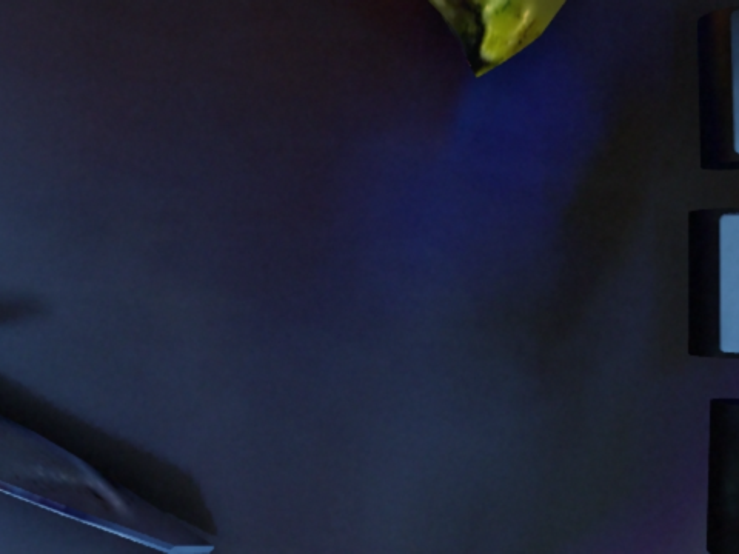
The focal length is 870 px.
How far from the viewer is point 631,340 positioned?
0.206 m

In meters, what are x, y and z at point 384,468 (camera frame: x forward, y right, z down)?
(0.181, 0.003, 0.040)

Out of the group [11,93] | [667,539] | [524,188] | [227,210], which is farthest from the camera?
[667,539]

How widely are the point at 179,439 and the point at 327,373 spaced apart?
0.030 metres

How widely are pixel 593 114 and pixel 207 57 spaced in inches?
3.27

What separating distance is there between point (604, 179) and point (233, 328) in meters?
0.087

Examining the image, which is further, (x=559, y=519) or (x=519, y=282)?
(x=559, y=519)

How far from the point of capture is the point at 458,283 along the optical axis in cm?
17.6

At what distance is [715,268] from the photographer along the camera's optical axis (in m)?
0.165

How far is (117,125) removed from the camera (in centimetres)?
13.6

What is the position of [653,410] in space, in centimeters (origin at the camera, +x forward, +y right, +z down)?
(21.7, 7.1, 3.3)

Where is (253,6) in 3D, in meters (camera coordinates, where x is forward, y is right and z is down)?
(0.141, -0.019, -0.044)

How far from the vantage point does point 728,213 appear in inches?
6.45

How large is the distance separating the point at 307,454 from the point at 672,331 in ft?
0.320

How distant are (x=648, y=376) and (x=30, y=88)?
0.505 feet

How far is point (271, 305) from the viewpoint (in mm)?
158

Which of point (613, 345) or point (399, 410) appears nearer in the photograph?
point (399, 410)

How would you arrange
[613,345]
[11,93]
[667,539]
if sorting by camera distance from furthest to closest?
[667,539] > [613,345] > [11,93]

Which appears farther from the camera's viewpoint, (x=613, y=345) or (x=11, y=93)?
(x=613, y=345)

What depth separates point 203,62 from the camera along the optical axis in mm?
140

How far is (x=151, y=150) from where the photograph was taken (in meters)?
0.140

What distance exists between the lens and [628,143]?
0.614 ft

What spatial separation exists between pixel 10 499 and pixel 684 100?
157 mm
